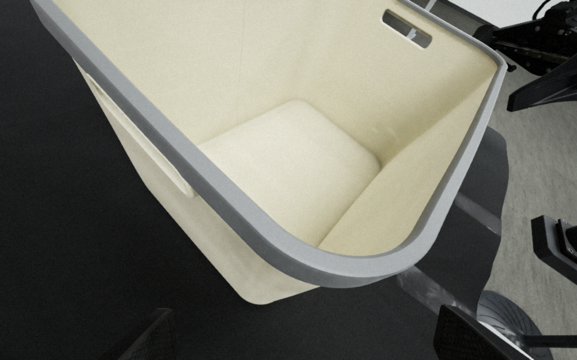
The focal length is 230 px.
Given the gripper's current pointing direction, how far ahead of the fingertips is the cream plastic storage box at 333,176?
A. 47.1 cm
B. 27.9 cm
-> B. 27.9 cm
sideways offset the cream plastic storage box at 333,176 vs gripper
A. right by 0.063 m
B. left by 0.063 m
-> A. right by 0.063 m
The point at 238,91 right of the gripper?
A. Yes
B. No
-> B. No
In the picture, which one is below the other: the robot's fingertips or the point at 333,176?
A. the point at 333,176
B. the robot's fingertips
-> B. the robot's fingertips
